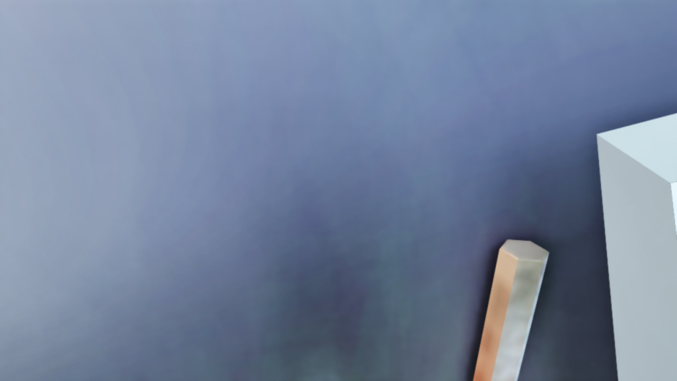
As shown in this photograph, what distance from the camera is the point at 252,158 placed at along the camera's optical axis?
7.9cm

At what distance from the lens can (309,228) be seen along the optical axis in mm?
84

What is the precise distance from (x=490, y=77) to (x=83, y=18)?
58 mm

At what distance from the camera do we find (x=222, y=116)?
7.6 cm

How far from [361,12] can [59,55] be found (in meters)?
0.043

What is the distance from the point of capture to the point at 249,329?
3.67 inches

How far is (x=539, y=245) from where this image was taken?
8.5 centimetres

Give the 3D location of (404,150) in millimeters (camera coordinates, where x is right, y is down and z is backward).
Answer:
(10, -6, -78)

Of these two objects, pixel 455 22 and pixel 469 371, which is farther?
pixel 469 371

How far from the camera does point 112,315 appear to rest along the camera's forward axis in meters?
0.092

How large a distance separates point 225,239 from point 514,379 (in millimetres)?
56

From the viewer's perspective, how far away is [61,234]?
0.085 metres

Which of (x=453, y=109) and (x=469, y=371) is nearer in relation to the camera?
(x=453, y=109)

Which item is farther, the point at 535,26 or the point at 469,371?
the point at 469,371

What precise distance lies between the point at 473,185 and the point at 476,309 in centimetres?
2.5

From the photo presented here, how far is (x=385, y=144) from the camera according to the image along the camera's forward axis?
0.256ft

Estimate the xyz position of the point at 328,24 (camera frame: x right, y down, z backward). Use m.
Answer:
(-0.001, -0.023, -0.071)
